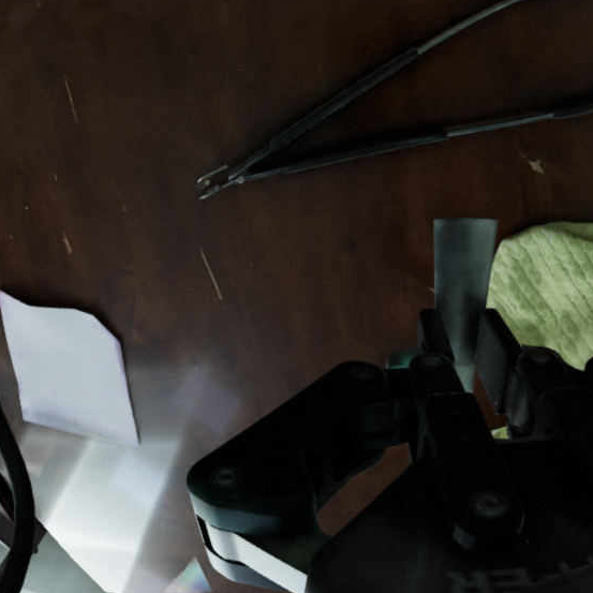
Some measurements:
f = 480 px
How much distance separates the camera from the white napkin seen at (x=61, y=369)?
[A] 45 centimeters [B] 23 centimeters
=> A
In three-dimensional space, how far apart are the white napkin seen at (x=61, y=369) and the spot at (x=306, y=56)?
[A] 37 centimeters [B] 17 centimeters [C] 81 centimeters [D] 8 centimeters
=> A
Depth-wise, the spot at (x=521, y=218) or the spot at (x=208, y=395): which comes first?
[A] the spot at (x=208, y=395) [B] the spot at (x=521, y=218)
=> B
